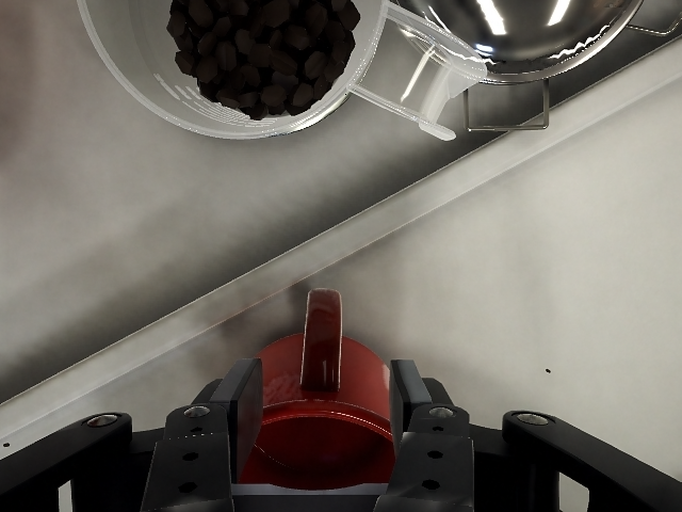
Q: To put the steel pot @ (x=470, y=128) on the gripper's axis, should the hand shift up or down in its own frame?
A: Up
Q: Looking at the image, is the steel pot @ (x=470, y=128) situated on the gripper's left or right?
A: Right
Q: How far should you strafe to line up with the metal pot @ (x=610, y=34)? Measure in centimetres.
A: Right: 9.9 cm
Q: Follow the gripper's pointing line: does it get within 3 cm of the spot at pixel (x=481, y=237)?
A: No
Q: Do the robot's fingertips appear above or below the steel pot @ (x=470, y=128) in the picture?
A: Below
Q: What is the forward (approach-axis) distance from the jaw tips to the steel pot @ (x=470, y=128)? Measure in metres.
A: 0.048 m
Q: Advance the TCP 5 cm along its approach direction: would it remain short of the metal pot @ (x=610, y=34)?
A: No
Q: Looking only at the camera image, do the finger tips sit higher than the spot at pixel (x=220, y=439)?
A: Yes
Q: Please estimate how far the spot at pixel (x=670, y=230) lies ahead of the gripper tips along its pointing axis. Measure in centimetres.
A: 8.5 cm
